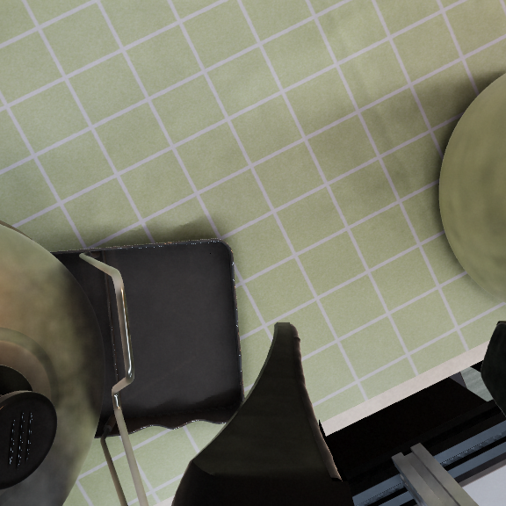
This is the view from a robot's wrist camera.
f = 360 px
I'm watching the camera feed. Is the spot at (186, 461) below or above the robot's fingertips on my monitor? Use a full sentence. The spot at (186, 461) appears below the robot's fingertips in the photo.
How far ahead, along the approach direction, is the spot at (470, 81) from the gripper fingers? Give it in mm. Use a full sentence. In the gripper's forward direction, the gap from the tips to the spot at (470, 81) measures 220 mm.
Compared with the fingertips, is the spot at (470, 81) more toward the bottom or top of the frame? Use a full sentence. The spot at (470, 81) is closer to the top edge than the fingertips.
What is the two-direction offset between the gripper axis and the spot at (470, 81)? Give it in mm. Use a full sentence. It's 131 mm to the right and 95 mm up in the gripper's frame.
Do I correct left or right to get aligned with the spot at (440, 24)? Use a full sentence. Aligning the TCP with the spot at (440, 24) requires a shift to the right.
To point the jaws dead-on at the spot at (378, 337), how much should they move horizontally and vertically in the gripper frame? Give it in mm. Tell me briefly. It's 61 mm to the right and 102 mm down.
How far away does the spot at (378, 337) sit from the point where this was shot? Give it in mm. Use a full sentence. The camera is separated from the spot at (378, 337) by 296 mm.
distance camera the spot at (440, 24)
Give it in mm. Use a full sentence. The range from the camera to the spot at (440, 24) is 282 mm.
